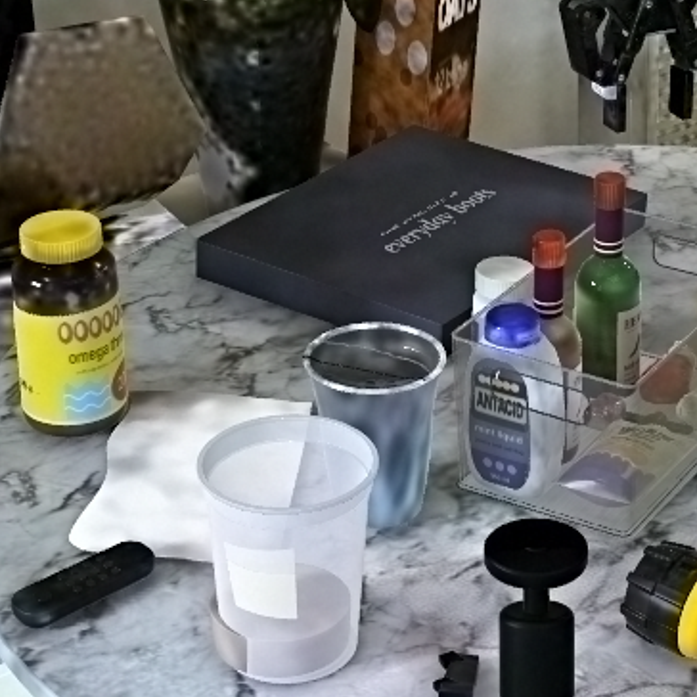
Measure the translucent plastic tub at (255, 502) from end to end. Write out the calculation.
Actual size ≈ 17.2 cm
Edges: (287, 413), (287, 683)
Size in pixels = 683 - 413 = 270 px
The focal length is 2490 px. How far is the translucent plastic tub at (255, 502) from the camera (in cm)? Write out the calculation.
Depth = focal length · actual size / size in pixels = 2490 · 17.2 / 270 = 158.6 cm
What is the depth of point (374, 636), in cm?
164.2
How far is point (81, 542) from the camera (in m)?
1.743
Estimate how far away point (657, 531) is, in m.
1.757
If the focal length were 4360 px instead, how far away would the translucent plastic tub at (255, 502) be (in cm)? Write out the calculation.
Depth = focal length · actual size / size in pixels = 4360 · 17.2 / 270 = 277.7 cm
